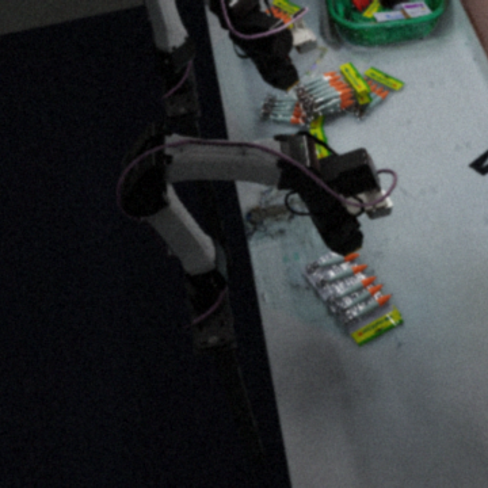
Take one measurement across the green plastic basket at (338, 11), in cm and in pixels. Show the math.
True size ≈ 23.6 cm
Edges: (335, 23), (436, 23)
Size in pixels = 436 − 335 = 101 px
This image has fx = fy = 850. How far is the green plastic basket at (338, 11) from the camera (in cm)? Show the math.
Depth = focal length × true size / size in pixels = 850 × 23.6 / 101 = 198.6 cm
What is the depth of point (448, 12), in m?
2.055
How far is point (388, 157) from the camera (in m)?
1.810
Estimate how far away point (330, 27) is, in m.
2.090
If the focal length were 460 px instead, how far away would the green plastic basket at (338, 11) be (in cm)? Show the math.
Depth = focal length × true size / size in pixels = 460 × 23.6 / 101 = 107.5 cm
